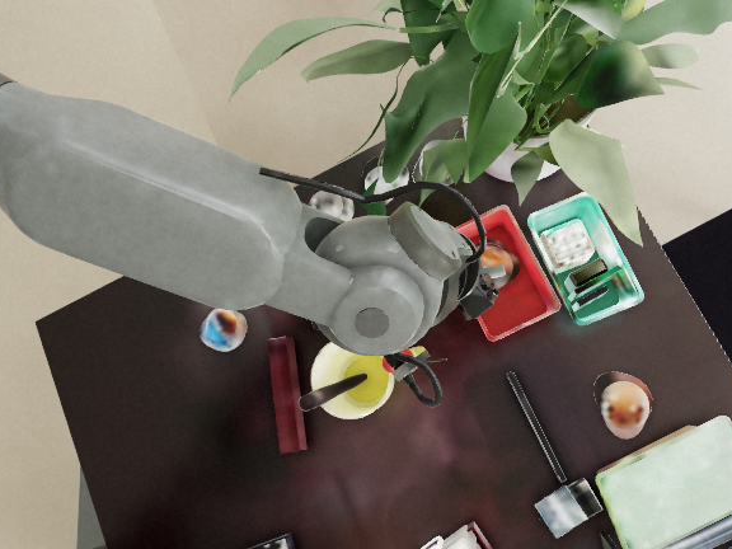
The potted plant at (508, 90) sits 0.502 metres from the camera.
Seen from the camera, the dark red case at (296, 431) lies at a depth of 0.732 metres.
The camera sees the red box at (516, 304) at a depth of 0.736 metres.
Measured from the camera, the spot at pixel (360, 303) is 0.359 metres away.
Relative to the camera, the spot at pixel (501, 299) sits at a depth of 0.742 metres.
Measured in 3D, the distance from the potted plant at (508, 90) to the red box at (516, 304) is 0.315 metres.
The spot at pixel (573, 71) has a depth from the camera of 0.513 metres.
